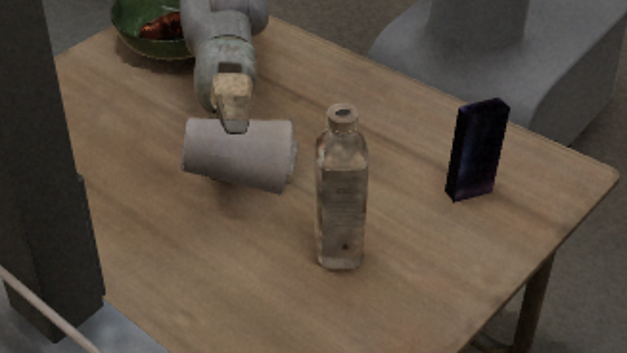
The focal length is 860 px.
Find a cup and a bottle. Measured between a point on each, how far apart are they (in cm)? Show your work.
Cup: pixel (246, 167), depth ≈ 99.2 cm
Bottle: pixel (348, 206), depth ≈ 94.9 cm
Difference across the image ≈ 11.7 cm
Depth difference = 99.2 - 94.9 = 4.3 cm
Total distance = √(difference across the image² + depth difference²) = √(11.7² + 4.3²) = 12.5 cm
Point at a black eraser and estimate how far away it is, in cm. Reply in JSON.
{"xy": [484, 135], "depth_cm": 103.5}
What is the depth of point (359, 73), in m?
1.324
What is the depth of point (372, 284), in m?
1.001
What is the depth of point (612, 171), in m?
1.125
